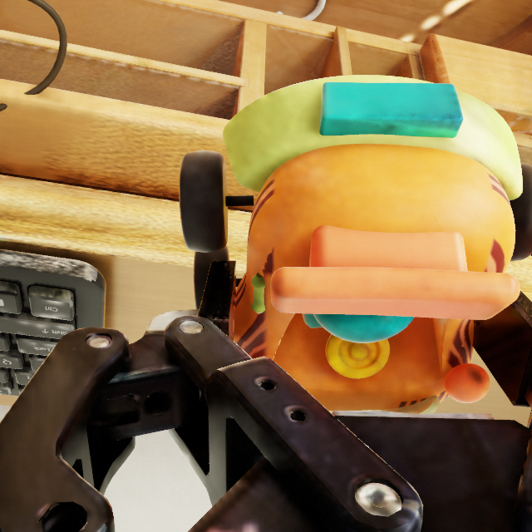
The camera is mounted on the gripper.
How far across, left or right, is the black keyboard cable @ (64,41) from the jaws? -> left by 11.4 centimetres
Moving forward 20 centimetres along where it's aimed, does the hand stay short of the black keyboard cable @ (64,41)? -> no
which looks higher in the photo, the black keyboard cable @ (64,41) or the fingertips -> the black keyboard cable @ (64,41)
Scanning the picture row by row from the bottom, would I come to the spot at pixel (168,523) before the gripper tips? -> yes
